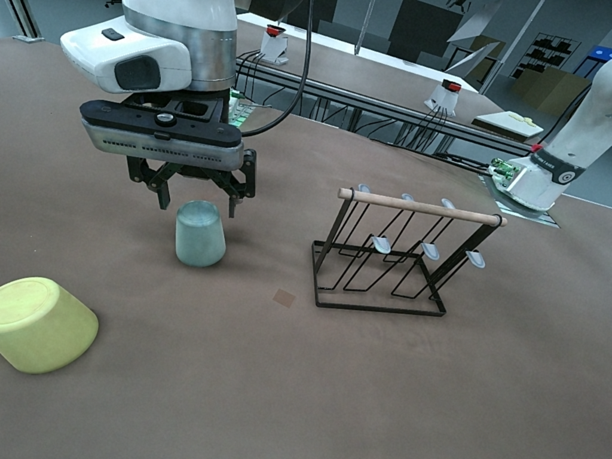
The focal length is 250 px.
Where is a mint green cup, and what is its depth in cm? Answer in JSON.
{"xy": [201, 229], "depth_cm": 35.6}
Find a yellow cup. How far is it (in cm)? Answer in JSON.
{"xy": [34, 326], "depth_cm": 23.3}
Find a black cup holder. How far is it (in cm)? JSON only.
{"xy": [491, 222], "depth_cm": 35.7}
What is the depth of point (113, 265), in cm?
37.0
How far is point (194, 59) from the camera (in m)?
0.206
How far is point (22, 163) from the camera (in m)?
0.468
